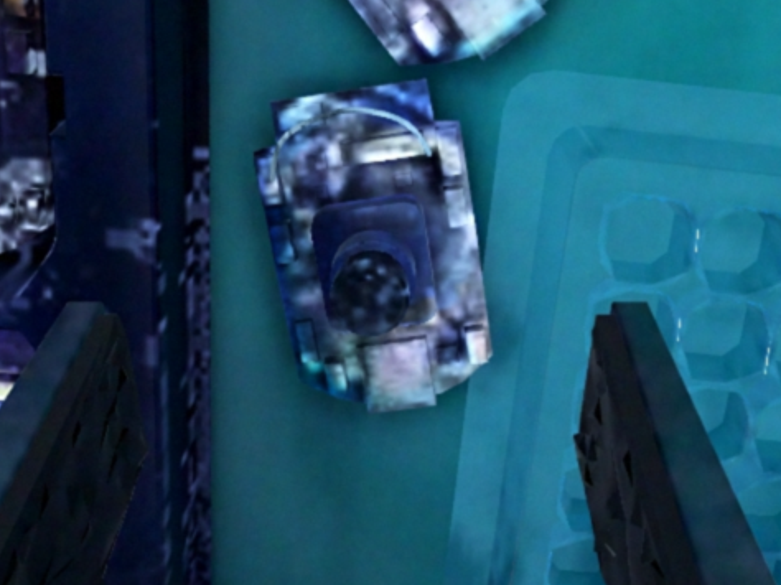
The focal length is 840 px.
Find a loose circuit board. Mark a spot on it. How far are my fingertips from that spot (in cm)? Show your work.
Where the fingertips would meet: pixel (360, 383), depth ≈ 10.2 cm
Loose circuit board: pixel (335, 160), depth ≈ 16.3 cm
Ahead = object depth - fingertip depth = 16.3 - 10.2 = 6.1 cm
Right of the fingertips ≈ -0.9 cm
Down from the fingertips ≈ -2.8 cm
Distance = √(ahead² + right² + down²) = √(6.1² + (-0.9)² + (-2.8)²) = 6.8 cm
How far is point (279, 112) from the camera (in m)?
0.159
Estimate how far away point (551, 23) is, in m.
0.163
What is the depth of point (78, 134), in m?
0.147
